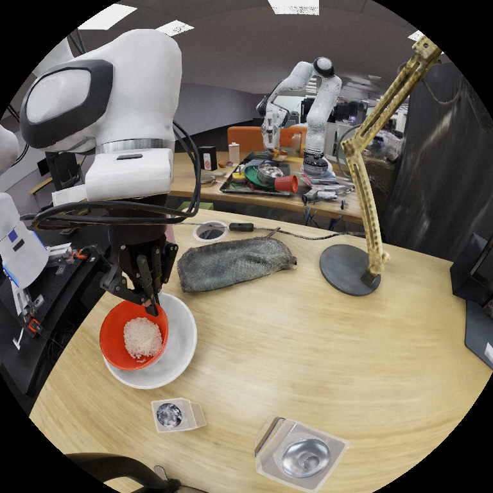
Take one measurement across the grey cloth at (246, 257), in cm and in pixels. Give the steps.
Actual span ≈ 23.1 cm
Opposite edges: (178, 274), (288, 248)
Apparent span = sqrt((288 - 178)^2 + (274 - 248)^2) = 113 px
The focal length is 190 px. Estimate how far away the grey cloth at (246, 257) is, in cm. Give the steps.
Depth = focal length * actual span / apparent span = 190 * 23.1 / 113 = 38.8 cm
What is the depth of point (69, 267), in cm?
36.8
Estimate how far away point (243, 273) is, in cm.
35.4
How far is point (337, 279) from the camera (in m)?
0.34
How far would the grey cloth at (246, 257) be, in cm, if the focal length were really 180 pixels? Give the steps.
Depth = focal length * actual span / apparent span = 180 * 23.1 / 113 = 36.8 cm
